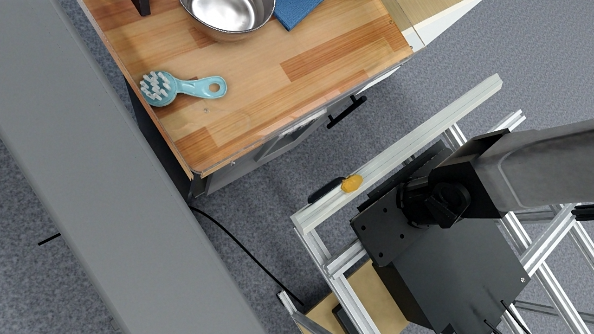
Depth reading at the light blue brush seen at (156, 92) (centimeters)? Format: JSON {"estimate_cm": 35.2}
Compute the depth of the surface at (488, 3) in camera coordinates. Use centimeters. Format: JSON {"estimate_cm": 154.2}
Say whether the surface at (393, 317) sits closer to the lens than the surface at (326, 257) does. Format: JSON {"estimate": false}
Report the depth value at the surface at (577, 140). Use centimeters. Format: JSON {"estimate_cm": 22.7}
